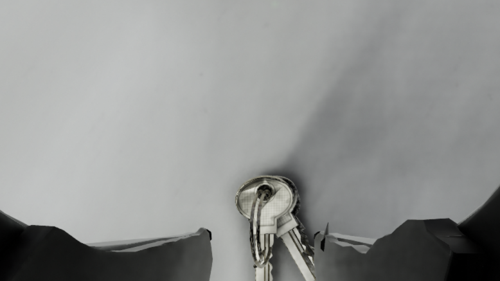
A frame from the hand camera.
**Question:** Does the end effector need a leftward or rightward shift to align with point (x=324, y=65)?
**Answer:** right

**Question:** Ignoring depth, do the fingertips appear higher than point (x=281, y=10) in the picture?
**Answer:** no

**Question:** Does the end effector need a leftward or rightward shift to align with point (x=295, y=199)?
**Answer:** right

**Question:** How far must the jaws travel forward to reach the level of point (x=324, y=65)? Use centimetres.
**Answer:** about 4.8 centimetres

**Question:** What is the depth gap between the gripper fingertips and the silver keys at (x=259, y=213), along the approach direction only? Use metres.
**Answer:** about 0.009 metres

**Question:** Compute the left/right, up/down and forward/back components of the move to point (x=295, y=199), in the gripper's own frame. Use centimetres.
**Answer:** right 1.1 centimetres / down 1.1 centimetres / forward 2.4 centimetres

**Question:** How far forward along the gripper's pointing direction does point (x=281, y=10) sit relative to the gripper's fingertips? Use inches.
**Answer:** about 2.2 inches

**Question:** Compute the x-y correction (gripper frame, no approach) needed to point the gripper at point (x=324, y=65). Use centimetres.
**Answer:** right 2.2 centimetres / up 3.2 centimetres

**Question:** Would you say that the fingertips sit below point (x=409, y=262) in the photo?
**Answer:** no

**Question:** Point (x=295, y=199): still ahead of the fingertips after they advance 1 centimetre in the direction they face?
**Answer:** yes

